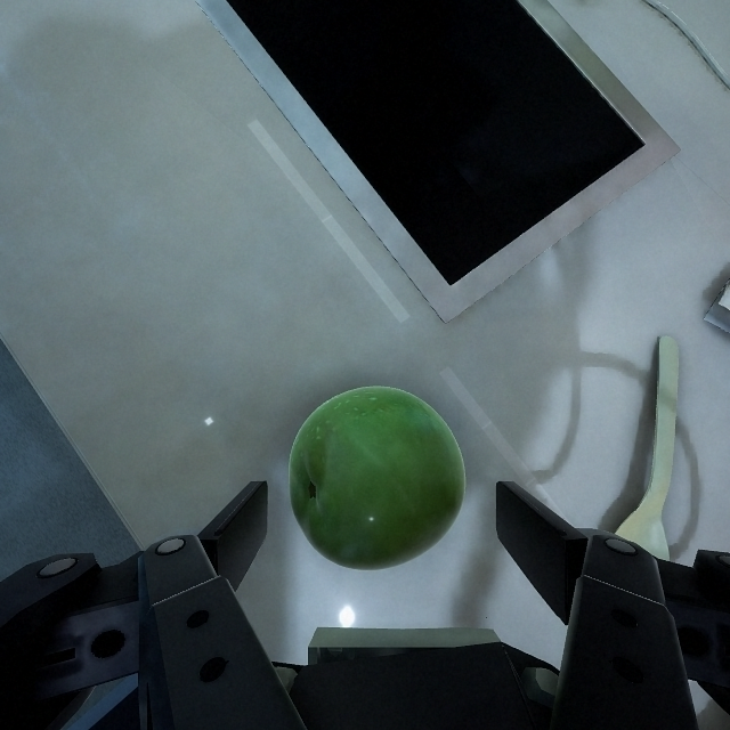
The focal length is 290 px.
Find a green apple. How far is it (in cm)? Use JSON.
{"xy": [371, 499], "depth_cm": 9.0}
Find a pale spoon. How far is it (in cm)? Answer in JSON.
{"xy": [648, 516], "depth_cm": 15.2}
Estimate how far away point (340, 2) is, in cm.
24.7
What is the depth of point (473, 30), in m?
0.219
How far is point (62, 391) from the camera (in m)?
0.157
